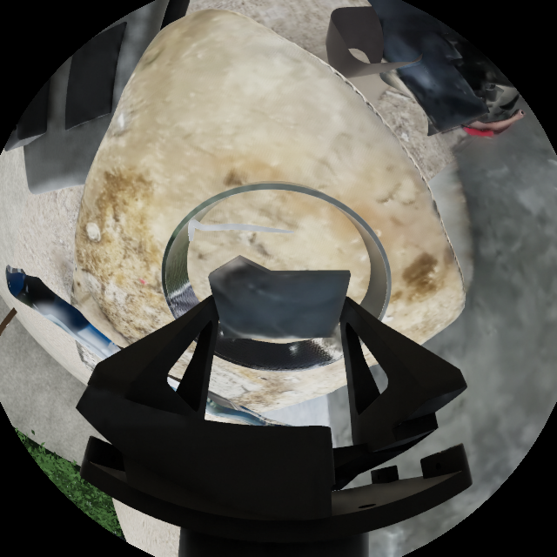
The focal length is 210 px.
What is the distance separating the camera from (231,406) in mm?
298

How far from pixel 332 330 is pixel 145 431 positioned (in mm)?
111

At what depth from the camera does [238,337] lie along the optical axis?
0.129 metres

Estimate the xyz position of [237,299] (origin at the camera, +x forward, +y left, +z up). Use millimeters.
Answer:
(110, 22, -11)

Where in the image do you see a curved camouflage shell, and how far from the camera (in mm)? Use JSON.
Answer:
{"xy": [63, 309], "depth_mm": 138}

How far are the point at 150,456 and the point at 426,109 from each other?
53.7 centimetres

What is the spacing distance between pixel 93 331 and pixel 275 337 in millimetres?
197

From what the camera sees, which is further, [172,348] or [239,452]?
[172,348]

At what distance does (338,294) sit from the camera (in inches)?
4.18

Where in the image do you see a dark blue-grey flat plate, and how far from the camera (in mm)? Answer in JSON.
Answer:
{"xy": [249, 298], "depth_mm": 109}

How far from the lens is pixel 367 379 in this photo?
90 mm

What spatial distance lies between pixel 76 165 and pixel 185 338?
19.10 inches

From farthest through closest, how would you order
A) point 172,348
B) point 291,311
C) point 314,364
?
point 314,364 → point 291,311 → point 172,348

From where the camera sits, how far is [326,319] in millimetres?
118

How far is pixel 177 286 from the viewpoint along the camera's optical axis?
0.155 meters

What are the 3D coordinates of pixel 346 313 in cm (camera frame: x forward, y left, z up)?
(10.4, -3.5, -1.8)

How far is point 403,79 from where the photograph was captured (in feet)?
0.710

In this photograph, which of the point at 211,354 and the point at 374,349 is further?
the point at 211,354

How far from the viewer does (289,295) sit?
10.7 cm
